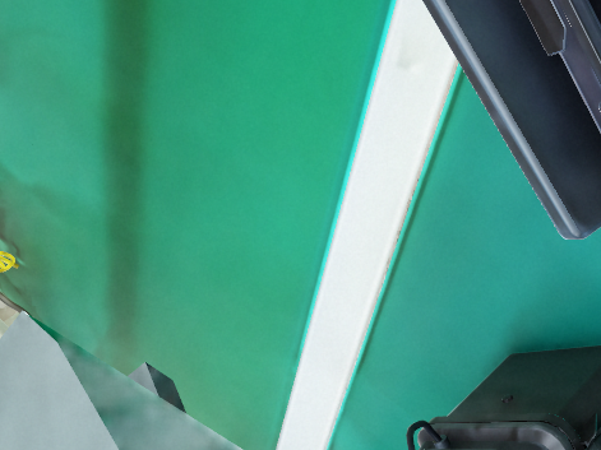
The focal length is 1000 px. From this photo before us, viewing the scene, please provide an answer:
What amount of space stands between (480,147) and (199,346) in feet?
1.29

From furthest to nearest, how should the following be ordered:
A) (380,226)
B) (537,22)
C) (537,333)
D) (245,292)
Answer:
(245,292)
(380,226)
(537,333)
(537,22)

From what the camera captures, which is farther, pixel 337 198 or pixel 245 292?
pixel 245 292

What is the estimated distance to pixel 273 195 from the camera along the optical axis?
2.164ft

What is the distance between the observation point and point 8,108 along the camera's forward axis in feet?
2.78

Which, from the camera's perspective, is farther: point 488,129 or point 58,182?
point 58,182

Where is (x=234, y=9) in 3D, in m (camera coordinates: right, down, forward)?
(-0.039, -0.127, 0.594)

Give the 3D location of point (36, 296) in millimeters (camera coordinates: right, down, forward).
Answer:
(-264, 72, 1010)

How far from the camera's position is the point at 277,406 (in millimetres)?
797

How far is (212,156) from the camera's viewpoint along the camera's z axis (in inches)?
26.93

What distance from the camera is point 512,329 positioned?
56.1 cm

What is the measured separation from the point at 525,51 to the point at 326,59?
231mm

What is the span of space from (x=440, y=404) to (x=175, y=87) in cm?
27.3

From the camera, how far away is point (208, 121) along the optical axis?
2.189ft

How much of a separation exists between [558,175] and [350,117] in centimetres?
24.0

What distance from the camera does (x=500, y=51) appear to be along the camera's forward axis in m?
0.34

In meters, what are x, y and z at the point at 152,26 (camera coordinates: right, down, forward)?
(-0.096, -0.129, 0.656)

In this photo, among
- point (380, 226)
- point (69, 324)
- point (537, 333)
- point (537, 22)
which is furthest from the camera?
point (69, 324)

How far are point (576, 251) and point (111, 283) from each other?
0.49 metres

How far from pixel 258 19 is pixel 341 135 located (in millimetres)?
82

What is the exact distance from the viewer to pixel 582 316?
52.0 cm

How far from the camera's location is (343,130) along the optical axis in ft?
1.91

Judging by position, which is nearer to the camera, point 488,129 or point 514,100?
point 514,100
